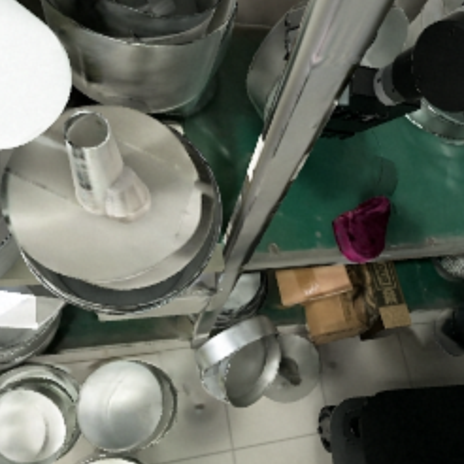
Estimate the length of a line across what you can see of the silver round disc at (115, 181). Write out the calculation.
True size ≈ 19.7 cm
Endpoints: (68, 276), (148, 116)
Size in pixels = √((148 − 68)² + (276 − 116)²) = 179 px
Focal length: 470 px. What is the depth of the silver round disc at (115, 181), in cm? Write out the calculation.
Depth = focal length × true size ÷ size in pixels = 470 × 19.7 ÷ 179 = 51.7 cm
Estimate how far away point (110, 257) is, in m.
0.471
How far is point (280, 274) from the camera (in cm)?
119.0
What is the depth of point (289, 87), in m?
0.344
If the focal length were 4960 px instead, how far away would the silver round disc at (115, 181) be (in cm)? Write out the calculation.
Depth = focal length × true size ÷ size in pixels = 4960 × 19.7 ÷ 179 = 545.9 cm
